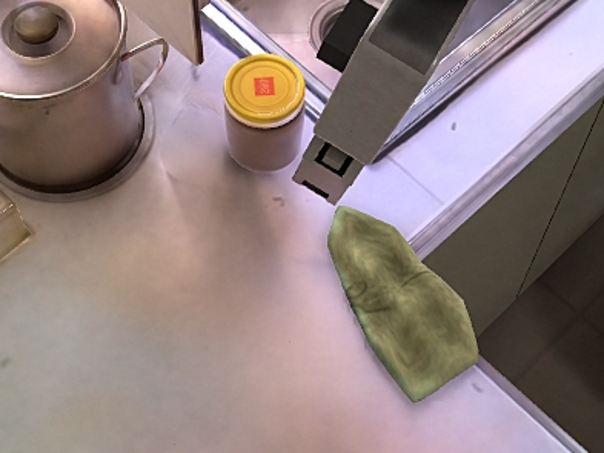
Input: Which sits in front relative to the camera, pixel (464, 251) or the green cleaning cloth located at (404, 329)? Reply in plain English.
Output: Weighing pixel (464, 251) against the green cleaning cloth located at (404, 329) for camera distance, the nearer is the green cleaning cloth located at (404, 329).
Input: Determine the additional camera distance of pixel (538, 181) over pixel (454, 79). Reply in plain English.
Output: The front-to-back separation from pixel (454, 79) back to pixel (538, 181) is 237 millimetres.
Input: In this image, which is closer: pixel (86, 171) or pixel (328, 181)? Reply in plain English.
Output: Weighing pixel (86, 171) against pixel (328, 181) for camera distance, the nearer is pixel (328, 181).
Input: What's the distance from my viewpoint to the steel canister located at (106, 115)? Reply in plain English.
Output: The steel canister located at (106, 115) appears at a camera distance of 897 millimetres.
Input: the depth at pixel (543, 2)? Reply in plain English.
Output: Pixel (543, 2) sits 1060 millimetres from the camera.
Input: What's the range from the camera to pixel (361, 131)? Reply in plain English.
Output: From where the picture was taken, pixel (361, 131) is about 626 millimetres away.
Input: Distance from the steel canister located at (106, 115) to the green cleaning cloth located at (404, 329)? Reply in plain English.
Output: The Euclidean distance from the green cleaning cloth located at (404, 329) to the steel canister located at (106, 115) measures 290 millimetres.
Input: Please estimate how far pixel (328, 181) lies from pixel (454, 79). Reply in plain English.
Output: In the real scene, pixel (328, 181) and pixel (454, 79) are separated by 322 millimetres, point to point.
